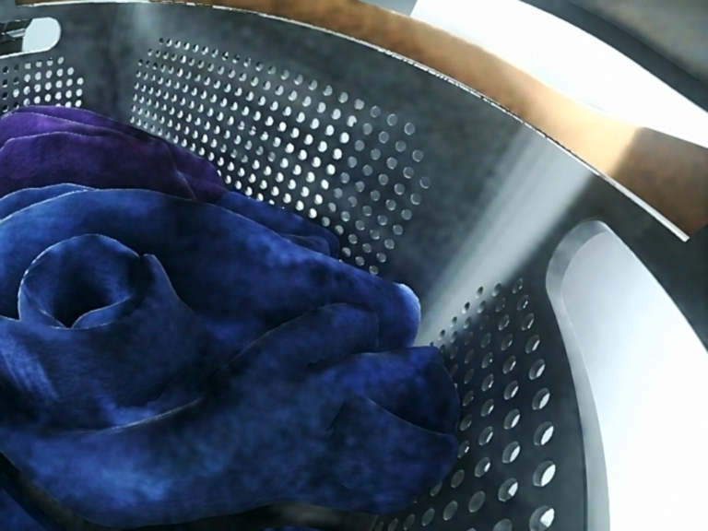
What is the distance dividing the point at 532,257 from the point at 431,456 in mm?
76

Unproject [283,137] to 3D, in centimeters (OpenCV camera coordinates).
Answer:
(-4.3, -7.7, 17.8)

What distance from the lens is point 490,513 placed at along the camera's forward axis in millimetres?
49

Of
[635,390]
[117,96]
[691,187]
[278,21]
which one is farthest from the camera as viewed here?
[117,96]

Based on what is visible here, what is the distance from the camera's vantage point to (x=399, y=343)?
0.15 metres

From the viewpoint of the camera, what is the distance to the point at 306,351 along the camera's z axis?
0.08m

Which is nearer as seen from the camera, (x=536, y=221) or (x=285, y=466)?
(x=285, y=466)

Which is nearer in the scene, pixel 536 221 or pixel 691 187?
pixel 691 187

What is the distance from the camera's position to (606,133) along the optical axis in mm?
85

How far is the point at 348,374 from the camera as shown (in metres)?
0.08

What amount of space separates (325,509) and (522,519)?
59mm

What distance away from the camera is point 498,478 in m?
0.06

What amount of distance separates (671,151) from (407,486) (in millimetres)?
116

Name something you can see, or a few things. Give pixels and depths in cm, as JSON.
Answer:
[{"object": "grey laundry basket", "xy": [507, 178], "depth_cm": 13.3}, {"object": "blue towel", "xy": [106, 334], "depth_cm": 5.2}]

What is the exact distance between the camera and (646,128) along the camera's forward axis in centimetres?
6.3

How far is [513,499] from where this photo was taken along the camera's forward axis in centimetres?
4.7

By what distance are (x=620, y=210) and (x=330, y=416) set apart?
0.09m

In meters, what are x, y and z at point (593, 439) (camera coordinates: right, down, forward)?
(0.045, 0.033, 0.042)
